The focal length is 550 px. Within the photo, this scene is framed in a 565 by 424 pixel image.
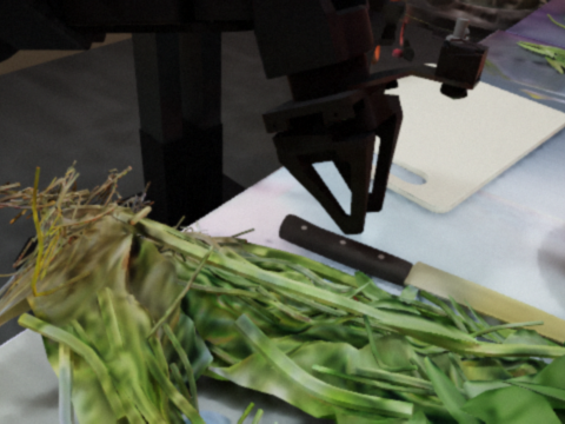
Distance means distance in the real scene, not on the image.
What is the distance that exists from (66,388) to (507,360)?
271 mm

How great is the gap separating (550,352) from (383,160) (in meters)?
0.175

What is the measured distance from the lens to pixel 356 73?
0.361 meters

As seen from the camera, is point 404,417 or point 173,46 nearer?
point 404,417

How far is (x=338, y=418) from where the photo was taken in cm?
29.1

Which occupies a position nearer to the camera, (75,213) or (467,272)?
(75,213)

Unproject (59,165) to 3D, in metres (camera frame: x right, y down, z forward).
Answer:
(-0.822, -0.171, 2.055)

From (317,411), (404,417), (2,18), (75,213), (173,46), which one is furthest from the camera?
(173,46)

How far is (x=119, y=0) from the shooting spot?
0.399 meters

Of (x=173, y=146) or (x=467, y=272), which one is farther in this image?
(x=173, y=146)

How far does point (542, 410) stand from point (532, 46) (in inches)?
32.43

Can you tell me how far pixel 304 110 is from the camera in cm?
34.6

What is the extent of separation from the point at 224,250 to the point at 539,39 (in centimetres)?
79.0

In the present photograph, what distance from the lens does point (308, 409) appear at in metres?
0.297

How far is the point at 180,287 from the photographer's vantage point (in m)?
0.308

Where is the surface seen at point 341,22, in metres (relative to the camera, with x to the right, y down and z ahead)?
(0.037, -0.118, 0.341)

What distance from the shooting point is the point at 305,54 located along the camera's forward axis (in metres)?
0.346

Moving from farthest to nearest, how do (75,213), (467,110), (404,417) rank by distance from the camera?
(467,110), (75,213), (404,417)

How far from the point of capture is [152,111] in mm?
1024

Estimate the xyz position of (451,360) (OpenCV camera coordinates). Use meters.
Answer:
(0.095, 0.084, 0.308)

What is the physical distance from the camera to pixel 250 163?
215.9 centimetres

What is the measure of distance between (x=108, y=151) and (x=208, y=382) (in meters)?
1.956

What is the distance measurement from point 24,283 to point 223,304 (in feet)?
0.381
